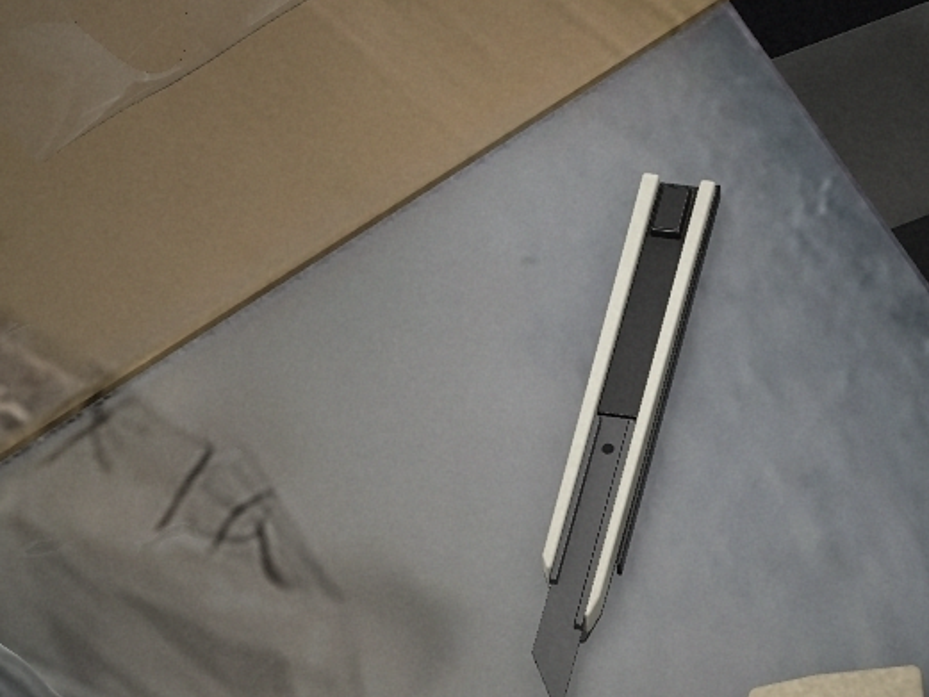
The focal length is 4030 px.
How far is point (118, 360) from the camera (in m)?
1.00
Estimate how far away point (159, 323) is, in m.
1.00
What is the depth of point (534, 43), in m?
1.06
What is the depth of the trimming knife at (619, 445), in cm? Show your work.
Real size ≈ 1.9 cm
Endpoints: (574, 434), (652, 454)
Size in the image = √((652 - 574)² + (454 - 434)²) = 81 px
Distance = focal length × real size / size in the image = 4030 × 1.9 / 81 = 94.5 cm
